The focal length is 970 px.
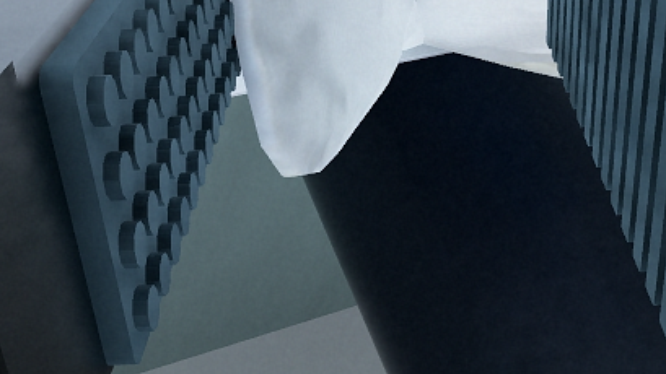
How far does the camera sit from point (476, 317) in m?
0.422

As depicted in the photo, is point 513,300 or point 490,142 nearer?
point 513,300

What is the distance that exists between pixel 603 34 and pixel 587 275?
350 millimetres

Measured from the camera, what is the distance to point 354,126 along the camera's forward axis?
0.139m

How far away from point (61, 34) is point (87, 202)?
1.0 centimetres

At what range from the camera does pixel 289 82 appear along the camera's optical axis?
110mm

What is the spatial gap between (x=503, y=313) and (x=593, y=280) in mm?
42

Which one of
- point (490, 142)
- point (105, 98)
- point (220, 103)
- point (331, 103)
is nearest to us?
point (105, 98)

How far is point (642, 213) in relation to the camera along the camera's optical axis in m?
0.071

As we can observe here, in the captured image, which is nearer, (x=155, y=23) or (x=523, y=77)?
(x=155, y=23)

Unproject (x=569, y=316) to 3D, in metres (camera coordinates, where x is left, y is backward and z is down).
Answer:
(-0.101, -0.410, 0.055)

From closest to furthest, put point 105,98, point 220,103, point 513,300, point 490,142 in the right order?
point 105,98 < point 220,103 < point 513,300 < point 490,142

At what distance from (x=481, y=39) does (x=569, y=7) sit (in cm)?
9.0

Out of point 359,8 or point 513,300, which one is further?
point 513,300

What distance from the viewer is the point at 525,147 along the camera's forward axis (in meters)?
0.445

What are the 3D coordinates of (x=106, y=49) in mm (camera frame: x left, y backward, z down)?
(14, -64, -9)

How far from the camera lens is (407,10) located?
0.169 metres

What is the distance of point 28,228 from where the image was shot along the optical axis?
54 millimetres

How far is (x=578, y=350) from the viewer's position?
404 mm

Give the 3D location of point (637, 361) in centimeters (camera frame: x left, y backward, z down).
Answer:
(-12.8, -40.1, 7.4)

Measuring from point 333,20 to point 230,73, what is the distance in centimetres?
2.7

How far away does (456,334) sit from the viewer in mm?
427

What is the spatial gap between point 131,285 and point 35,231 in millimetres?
12
